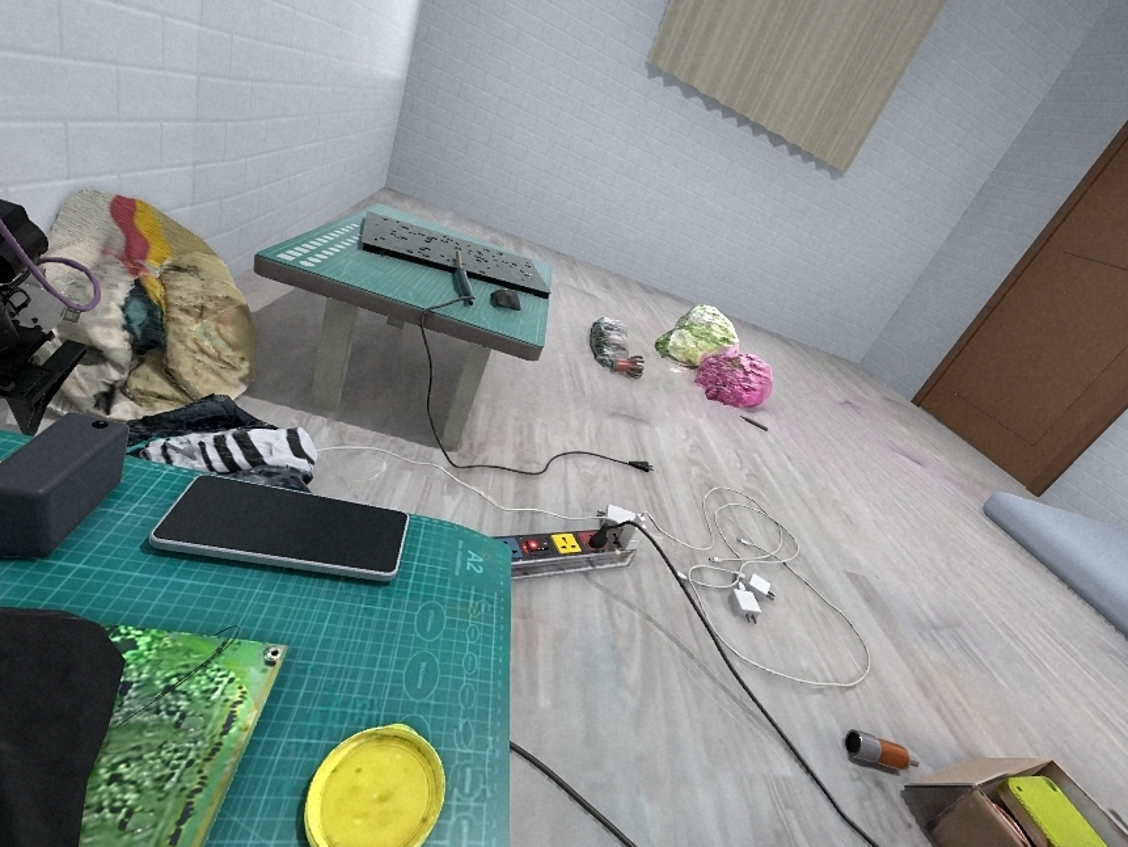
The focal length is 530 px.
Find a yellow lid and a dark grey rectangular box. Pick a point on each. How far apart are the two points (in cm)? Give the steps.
Yellow lid: pixel (355, 783), depth ≈ 29.6 cm
Dark grey rectangular box: pixel (50, 475), depth ≈ 31.5 cm
Offset in the image plane ≈ 25.8 cm
Depth offset = 31.5 − 29.6 = 1.9 cm
Straight-line distance = √(offset in the image plane² + depth offset²) = √(25.8² + 1.9²) = 25.9 cm
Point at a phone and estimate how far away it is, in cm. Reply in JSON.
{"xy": [220, 514], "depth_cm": 38.9}
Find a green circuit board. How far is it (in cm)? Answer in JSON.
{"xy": [143, 842], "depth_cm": 22.7}
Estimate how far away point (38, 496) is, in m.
0.30
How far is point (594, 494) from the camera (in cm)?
107.1
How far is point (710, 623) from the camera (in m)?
0.86
